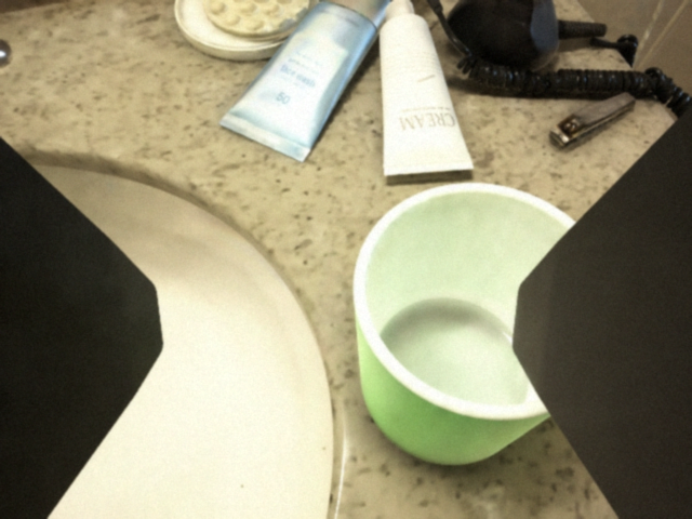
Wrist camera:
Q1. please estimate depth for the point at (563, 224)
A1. Maybe 6.9 in.

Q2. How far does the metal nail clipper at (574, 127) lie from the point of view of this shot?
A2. About 11.7 in.

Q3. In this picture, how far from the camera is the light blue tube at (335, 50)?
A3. The camera is 12.4 in from the light blue tube at (335, 50).

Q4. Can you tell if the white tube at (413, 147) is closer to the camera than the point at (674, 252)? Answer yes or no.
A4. no

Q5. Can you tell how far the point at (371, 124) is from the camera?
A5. 12.3 in or so.

